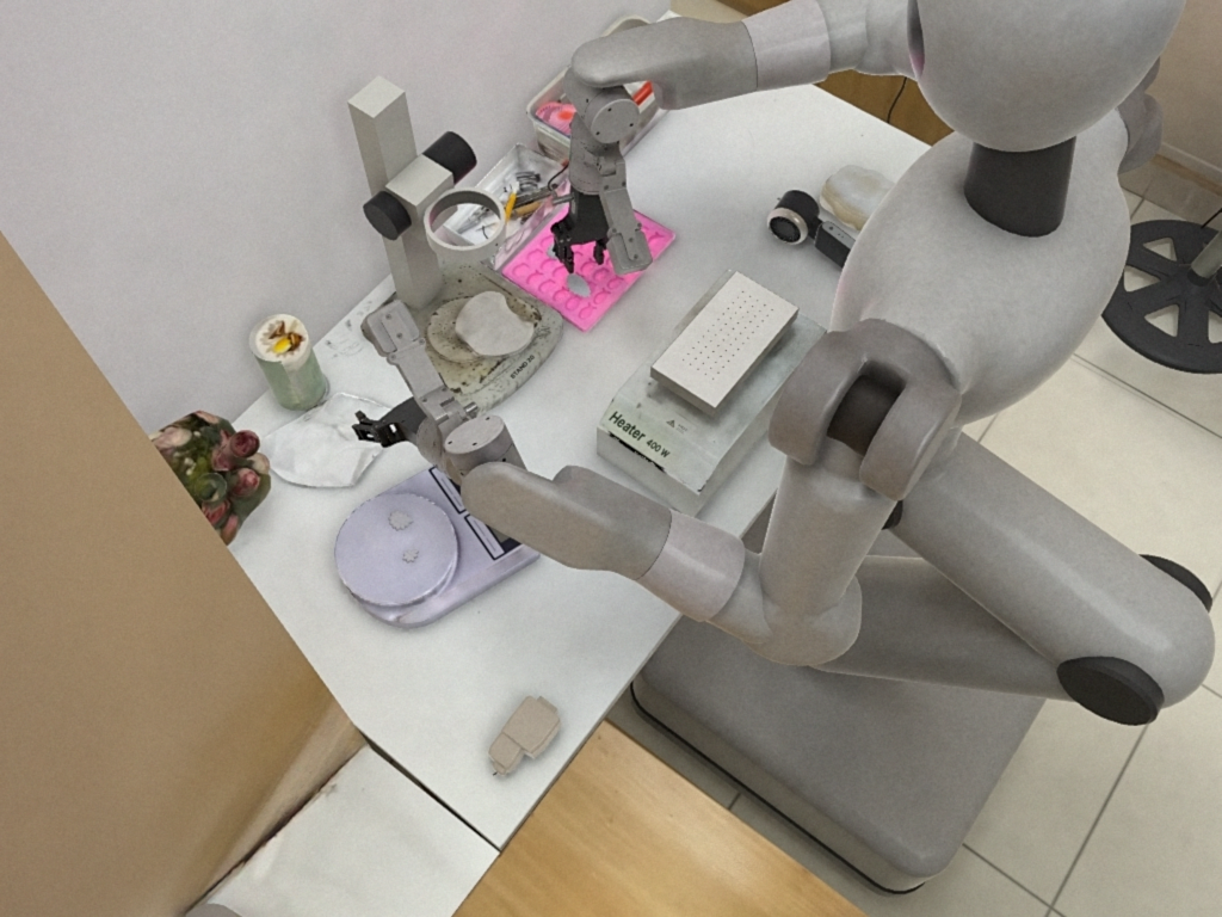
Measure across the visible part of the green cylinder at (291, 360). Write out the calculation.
Physical size ~ 6.6 cm
Edges: (263, 375), (313, 350)
Size in the image = sqrt((313 - 263)**2 + (375 - 350)**2) = 56 px
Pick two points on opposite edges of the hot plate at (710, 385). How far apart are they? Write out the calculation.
Physical size ~ 27.6 cm
Edges: (638, 483), (777, 295)
Size in the image = sqrt((777 - 638)**2 + (483 - 295)**2) = 234 px
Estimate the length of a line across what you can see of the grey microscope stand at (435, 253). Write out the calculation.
Physical size ~ 41.0 cm
Edges: (352, 97), (511, 395)
Size in the image = sqrt((511 - 352)**2 + (395 - 97)**2) = 338 px
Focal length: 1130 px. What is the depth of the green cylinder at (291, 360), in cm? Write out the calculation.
Depth = focal length * physical size / size in the image = 1130 * 6.6 / 56 = 133.2 cm
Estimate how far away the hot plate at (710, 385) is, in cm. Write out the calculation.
Depth = focal length * physical size / size in the image = 1130 * 27.6 / 234 = 133.3 cm
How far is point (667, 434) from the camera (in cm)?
129.9
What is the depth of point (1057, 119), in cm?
77.2
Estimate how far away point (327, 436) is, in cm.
138.1
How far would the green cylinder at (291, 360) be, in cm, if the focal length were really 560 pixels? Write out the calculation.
Depth = focal length * physical size / size in the image = 560 * 6.6 / 56 = 66.0 cm
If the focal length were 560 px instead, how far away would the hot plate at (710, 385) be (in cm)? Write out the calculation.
Depth = focal length * physical size / size in the image = 560 * 27.6 / 234 = 66.1 cm
